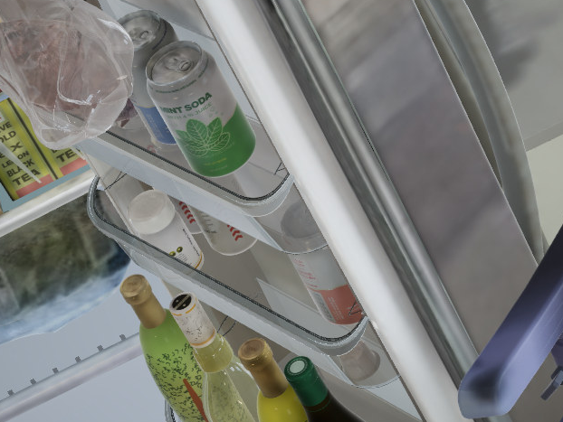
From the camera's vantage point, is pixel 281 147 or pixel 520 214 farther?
pixel 520 214

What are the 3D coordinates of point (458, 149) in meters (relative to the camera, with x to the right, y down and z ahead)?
(0.152, -0.053, 2.353)

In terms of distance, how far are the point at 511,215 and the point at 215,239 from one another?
13.58 inches

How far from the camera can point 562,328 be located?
1.734m

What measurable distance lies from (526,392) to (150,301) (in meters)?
0.397

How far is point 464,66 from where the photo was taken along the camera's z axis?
2.377 m

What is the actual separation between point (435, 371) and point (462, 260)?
0.125 metres

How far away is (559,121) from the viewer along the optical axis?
2.967m

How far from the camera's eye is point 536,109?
2993 millimetres

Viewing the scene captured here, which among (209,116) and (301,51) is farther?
(209,116)

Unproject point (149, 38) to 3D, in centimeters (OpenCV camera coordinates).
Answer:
(-11.8, -15.5, 244.7)

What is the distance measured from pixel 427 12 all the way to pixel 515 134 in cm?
86.2

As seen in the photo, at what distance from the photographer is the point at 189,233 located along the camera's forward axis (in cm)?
264.9

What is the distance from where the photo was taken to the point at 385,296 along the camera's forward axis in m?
2.396

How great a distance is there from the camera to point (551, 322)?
1.724 meters

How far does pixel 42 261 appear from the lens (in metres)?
3.112

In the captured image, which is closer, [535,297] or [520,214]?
[535,297]

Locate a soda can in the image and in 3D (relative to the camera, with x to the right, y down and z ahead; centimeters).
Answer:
(227, 133), at (-4.8, -6.9, 242.7)
